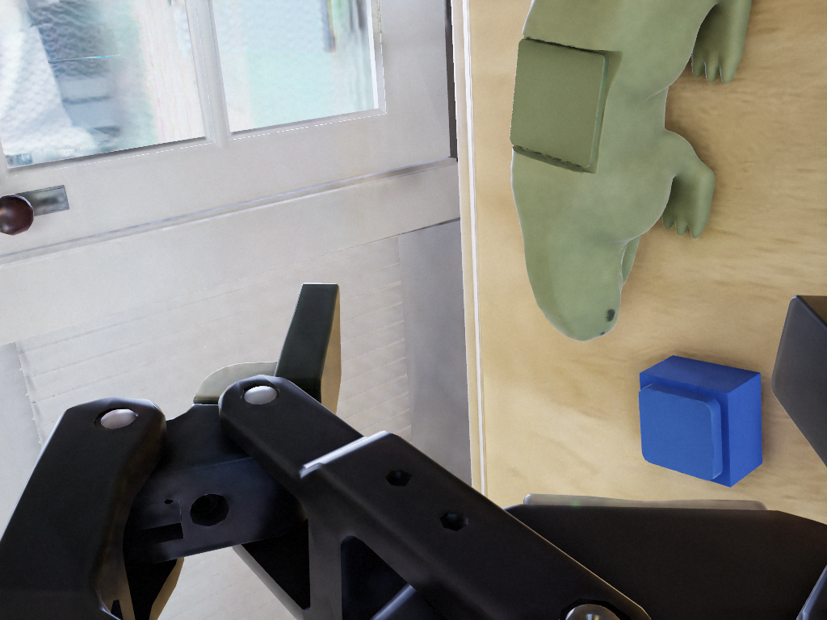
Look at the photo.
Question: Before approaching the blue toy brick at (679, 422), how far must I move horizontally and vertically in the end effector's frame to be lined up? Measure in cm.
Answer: 5.5 centimetres right, 7.1 centimetres down

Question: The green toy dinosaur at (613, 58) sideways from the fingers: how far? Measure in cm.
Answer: 2.2 centimetres right

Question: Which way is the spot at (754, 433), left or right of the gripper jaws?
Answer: right

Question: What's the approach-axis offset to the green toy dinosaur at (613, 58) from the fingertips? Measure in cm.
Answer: 6.1 centimetres

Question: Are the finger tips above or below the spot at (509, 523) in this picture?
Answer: above

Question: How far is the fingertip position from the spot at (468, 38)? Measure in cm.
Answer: 17.8 centimetres

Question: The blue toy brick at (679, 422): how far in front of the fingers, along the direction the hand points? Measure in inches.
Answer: 2.4 inches

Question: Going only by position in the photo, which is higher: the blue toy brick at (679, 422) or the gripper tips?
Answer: the gripper tips

